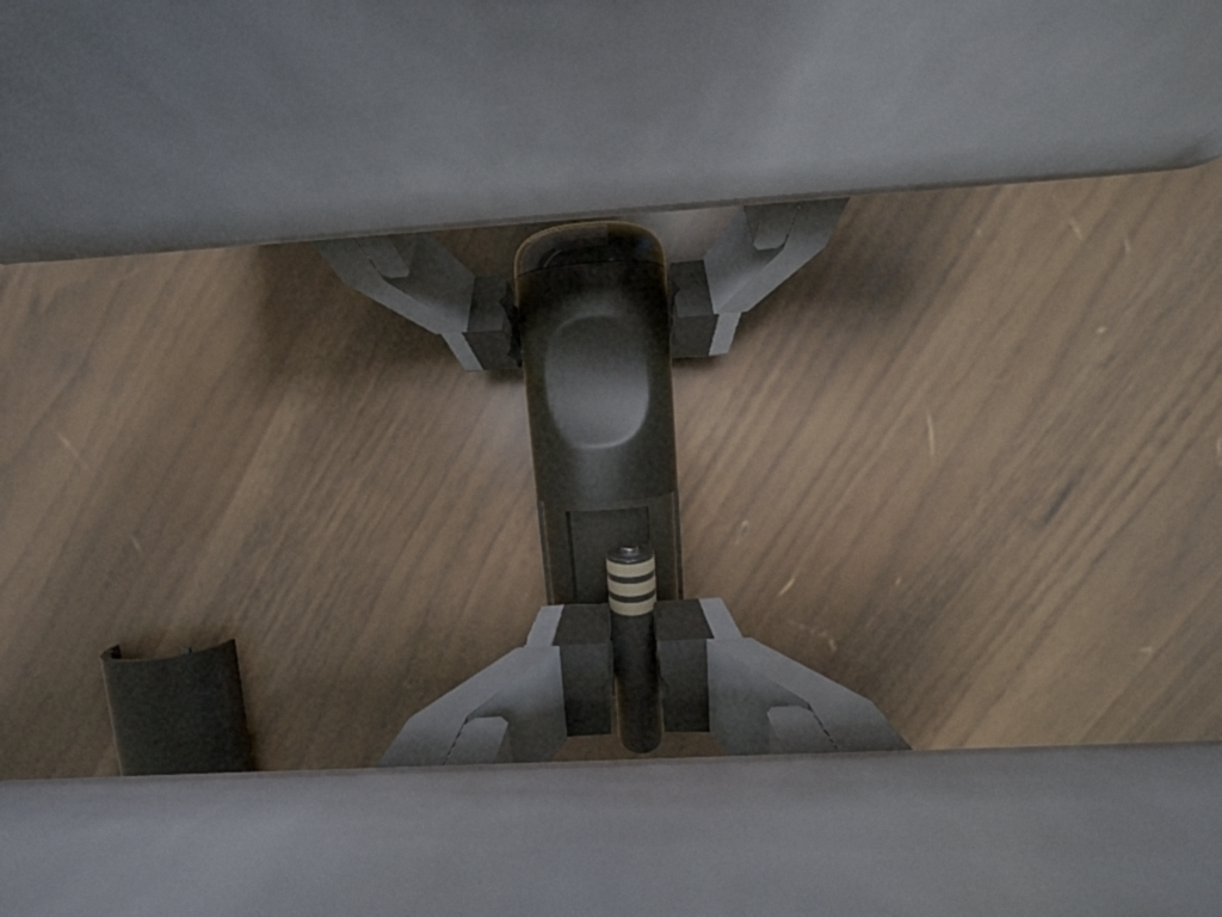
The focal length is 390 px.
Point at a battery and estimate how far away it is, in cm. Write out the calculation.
Pixel: (625, 628)
Endpoints: (629, 543), (640, 753)
Apparent size = √((640 − 629)² + (753 − 543)²) = 210 px
True size ≈ 4.5 cm
Distance from the camera = focal length × true size ÷ apparent size = 390 × 4.5 ÷ 210 = 8.4 cm
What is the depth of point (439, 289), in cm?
8.5
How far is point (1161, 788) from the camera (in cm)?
2.9
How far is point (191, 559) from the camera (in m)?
0.128
